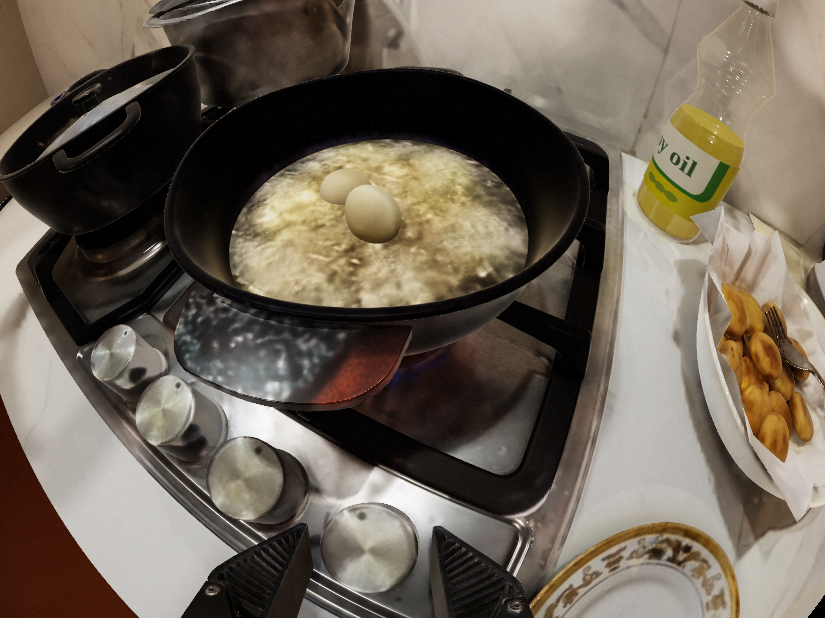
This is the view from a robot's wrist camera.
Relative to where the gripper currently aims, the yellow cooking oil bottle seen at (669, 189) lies 24.4 cm right and 19.6 cm up.
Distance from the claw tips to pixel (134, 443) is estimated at 15.2 cm.
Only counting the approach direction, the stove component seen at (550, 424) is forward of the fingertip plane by 4.7 cm.
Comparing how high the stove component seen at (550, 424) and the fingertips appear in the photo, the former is higher.
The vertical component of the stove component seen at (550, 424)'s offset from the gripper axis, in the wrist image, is 3.6 cm up.
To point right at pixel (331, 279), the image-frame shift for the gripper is up.
